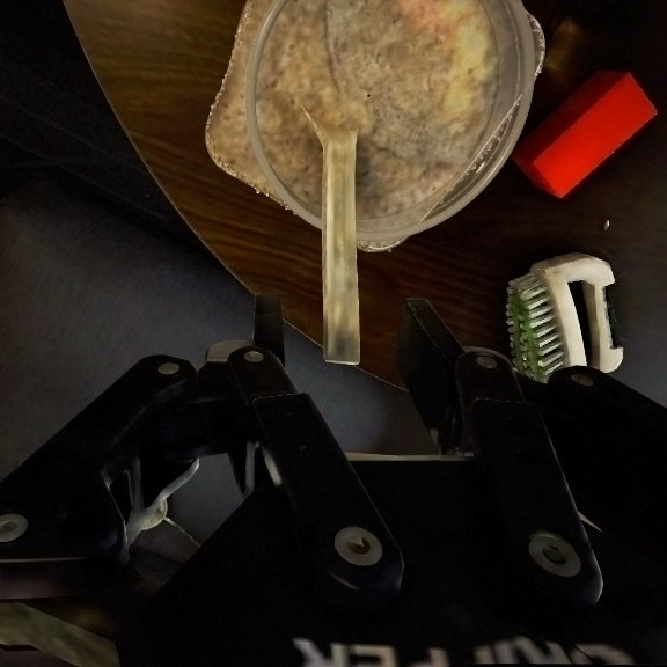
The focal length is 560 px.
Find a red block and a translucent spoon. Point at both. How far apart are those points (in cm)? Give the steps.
Red block: pixel (579, 119), depth ≈ 28.8 cm
Translucent spoon: pixel (336, 257), depth ≈ 17.8 cm
Gap in the image plane ≈ 16.6 cm
Depth gap = 28.8 − 17.8 = 11.0 cm
Straight-line distance = √(gap in the image plane² + depth gap²) = √(16.6² + 11.0²) = 19.9 cm
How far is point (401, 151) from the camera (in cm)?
20.4
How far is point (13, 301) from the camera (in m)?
1.129
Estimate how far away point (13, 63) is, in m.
1.262
